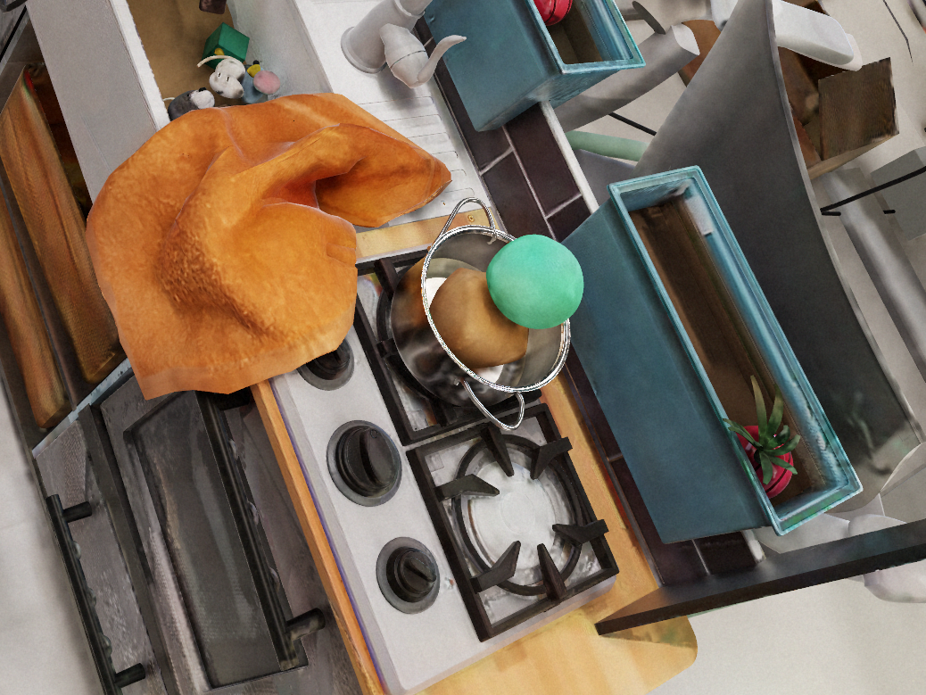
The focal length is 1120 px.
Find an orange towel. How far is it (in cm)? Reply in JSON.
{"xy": [249, 293], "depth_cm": 76.5}
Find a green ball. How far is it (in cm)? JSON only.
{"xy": [535, 276], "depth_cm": 73.5}
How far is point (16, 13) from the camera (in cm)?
105.5
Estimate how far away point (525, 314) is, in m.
0.744
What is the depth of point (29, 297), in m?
1.165
